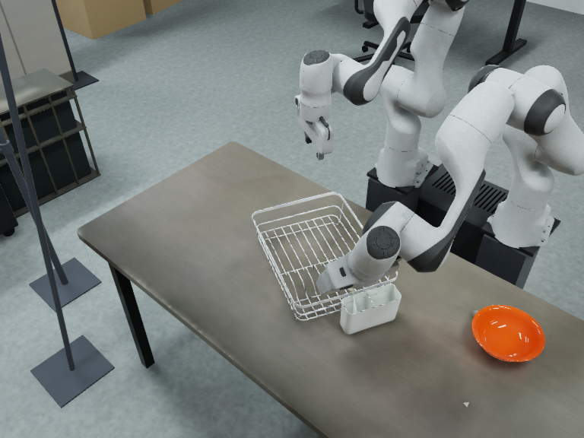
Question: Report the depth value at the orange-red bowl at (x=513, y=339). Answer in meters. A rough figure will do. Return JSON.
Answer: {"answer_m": 1.4}

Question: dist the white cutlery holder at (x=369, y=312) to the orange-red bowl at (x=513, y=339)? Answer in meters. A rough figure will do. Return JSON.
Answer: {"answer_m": 0.4}

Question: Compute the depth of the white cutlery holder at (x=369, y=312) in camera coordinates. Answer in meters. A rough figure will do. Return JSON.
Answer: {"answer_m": 1.4}

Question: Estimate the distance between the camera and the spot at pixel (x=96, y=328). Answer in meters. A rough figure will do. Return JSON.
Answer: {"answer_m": 2.3}

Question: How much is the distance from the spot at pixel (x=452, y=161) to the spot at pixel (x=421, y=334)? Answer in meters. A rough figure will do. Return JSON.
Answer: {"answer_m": 0.5}

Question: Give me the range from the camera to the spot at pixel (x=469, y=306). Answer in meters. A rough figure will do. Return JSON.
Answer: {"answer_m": 1.5}

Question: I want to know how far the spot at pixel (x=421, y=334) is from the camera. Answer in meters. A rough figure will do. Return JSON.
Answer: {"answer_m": 1.4}

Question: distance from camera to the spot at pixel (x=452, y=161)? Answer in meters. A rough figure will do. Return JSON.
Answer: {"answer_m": 1.1}

